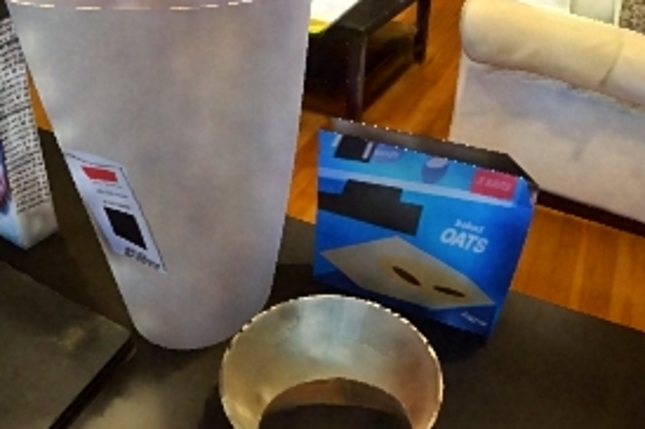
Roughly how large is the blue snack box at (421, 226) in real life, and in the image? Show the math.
True size ≈ 18.4 cm
Edges: (317, 200), (522, 251)
Size in pixels = √((522 - 317)² + (251 - 200)²) = 211 px
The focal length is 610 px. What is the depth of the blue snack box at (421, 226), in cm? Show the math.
Depth = focal length × true size / size in pixels = 610 × 18.4 / 211 = 53.2 cm
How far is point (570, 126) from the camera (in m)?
1.657
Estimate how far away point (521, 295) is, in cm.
56.2
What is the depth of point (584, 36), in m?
1.530
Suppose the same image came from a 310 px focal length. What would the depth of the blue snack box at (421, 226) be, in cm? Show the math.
Depth = focal length × true size / size in pixels = 310 × 18.4 / 211 = 27.0 cm
